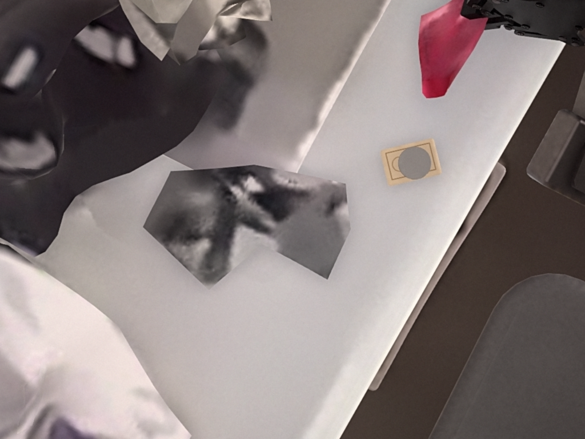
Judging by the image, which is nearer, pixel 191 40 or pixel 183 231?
pixel 191 40

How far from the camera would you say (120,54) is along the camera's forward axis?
144.8cm

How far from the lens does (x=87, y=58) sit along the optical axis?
144.6 centimetres

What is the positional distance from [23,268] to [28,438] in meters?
0.113

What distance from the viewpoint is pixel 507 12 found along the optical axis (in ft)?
4.549

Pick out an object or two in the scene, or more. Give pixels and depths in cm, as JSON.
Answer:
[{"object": "beige rectangular slip", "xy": [390, 163], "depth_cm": 145.9}, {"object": "grey disc", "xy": [419, 167], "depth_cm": 145.5}]

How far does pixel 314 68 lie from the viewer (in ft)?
4.850

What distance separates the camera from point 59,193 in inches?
57.38

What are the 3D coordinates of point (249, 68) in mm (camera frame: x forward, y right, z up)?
(1482, -30, 105)

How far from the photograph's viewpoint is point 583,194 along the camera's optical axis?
50.68 inches

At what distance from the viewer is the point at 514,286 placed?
193.1cm

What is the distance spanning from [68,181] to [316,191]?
0.562 feet

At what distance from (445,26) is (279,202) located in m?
0.166

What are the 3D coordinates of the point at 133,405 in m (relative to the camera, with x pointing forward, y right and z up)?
(1.419, -0.106, -0.125)

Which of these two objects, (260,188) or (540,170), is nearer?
(540,170)

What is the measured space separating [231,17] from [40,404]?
0.289 metres

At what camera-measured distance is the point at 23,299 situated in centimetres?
140.7
